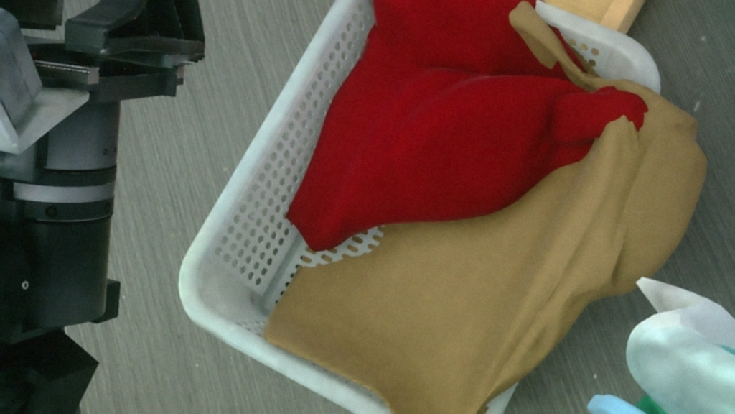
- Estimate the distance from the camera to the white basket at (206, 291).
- The white basket at (206, 291) appears at a camera distance of 81.7 centimeters.
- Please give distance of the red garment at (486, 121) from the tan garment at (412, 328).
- Between the red garment at (486, 121) and the tan garment at (412, 328), the distance is 17.4 centimeters.
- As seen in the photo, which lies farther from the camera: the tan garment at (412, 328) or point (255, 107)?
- Of the tan garment at (412, 328) and point (255, 107), the one sitting further away is point (255, 107).
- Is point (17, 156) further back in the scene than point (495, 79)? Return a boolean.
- false
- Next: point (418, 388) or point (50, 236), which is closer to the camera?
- Between point (418, 388) and point (50, 236), the one that comes first in depth is point (50, 236).
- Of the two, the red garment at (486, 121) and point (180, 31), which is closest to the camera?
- Comparing how far the red garment at (486, 121) and point (180, 31) are from the camera, the nearer is point (180, 31).
